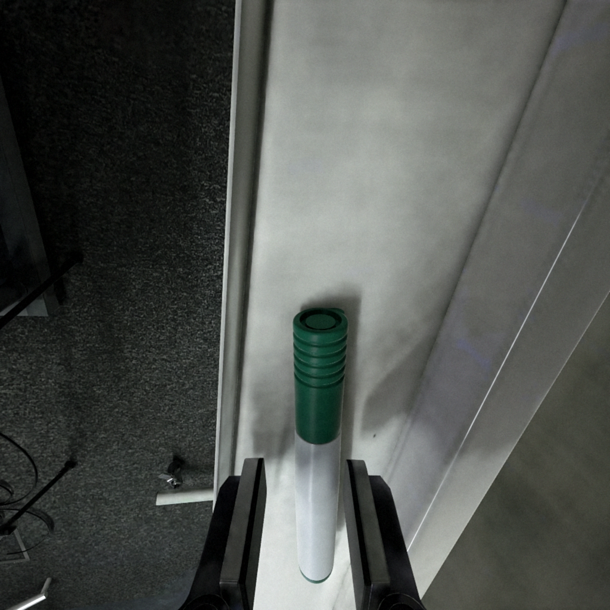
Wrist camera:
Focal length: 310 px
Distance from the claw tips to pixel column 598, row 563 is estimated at 40.2 centimetres.
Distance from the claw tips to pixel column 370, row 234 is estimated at 8.8 centimetres.
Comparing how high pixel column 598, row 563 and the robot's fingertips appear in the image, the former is lower.
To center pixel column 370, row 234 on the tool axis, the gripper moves 1.9 centimetres to the right and 8.4 centimetres up.
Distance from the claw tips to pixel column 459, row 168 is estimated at 11.2 centimetres.
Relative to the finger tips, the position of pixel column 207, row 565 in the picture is lower.
